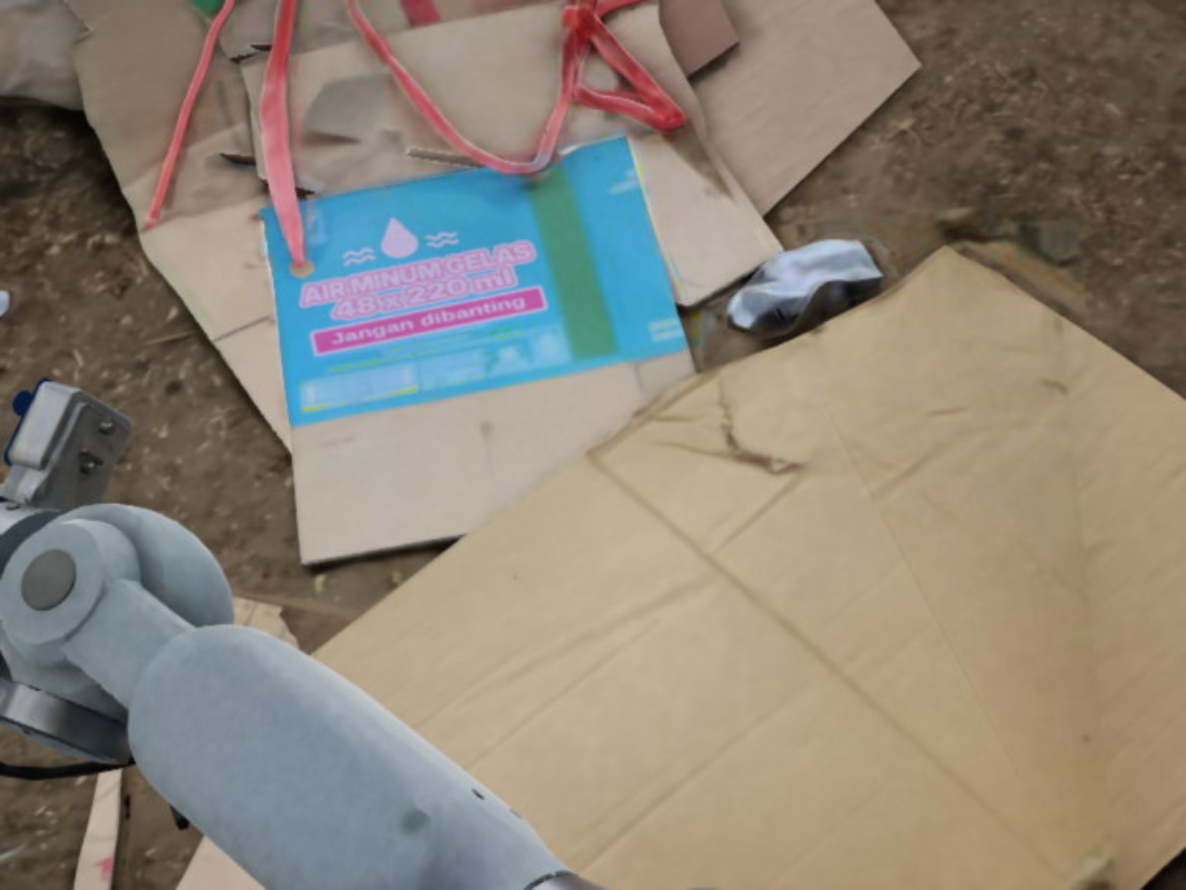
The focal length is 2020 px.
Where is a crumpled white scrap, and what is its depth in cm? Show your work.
Position in the image: (825, 274)
Endpoints: (727, 321), (866, 250)
Size in the image = √((866 − 727)² + (321 − 250)²) = 156 px
Physical size ≈ 12.4 cm
Depth = focal length × physical size ÷ size in the image = 2020 × 12.4 ÷ 156 = 160.6 cm
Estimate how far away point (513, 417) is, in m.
1.521
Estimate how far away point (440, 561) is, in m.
1.434
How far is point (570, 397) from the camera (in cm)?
152.8
